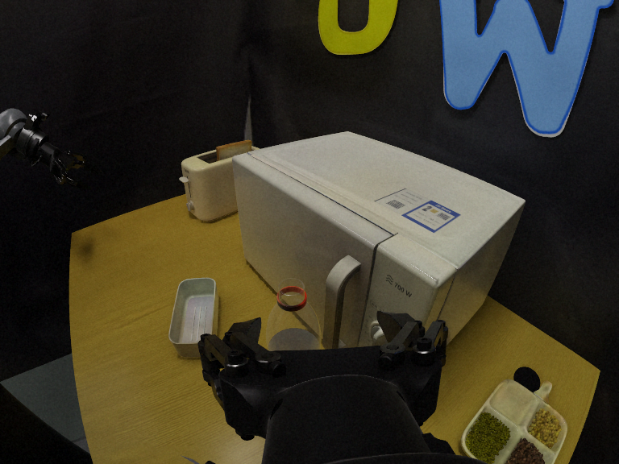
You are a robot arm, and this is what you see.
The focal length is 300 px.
Input: Identify the one closer to the camera: the spot at (204, 170) or the small open container at (187, 308).
Output: The small open container at (187, 308)
Input: At what distance from the camera does the white divided dish at (516, 408) appear? Roughly is fine. Write numbers in words.
Output: Fourteen inches
Input: What depth would a depth sensor at the camera report for the spot at (346, 229)? Roughly is fine. Write numbers in words.
Output: Thirteen inches
Input: I want to know how far the spot at (313, 230) is from the camera. Roughly is fine. Write numbers in words.
Output: Fifteen inches
Input: I want to know how far the spot at (373, 171) is from the camera. Roughly is fine. Write numbers in words.
Output: Eighteen inches
Input: What distance separates the spot at (326, 387) from the camera? Roughly is fine. Write numbers in words.
Output: Three inches
Input: If you stretched a string from the small open container at (187, 308) straight to the white divided dish at (516, 408), how long would it be? Roughly is fine. Write numbers in words.
Output: Twenty-four inches
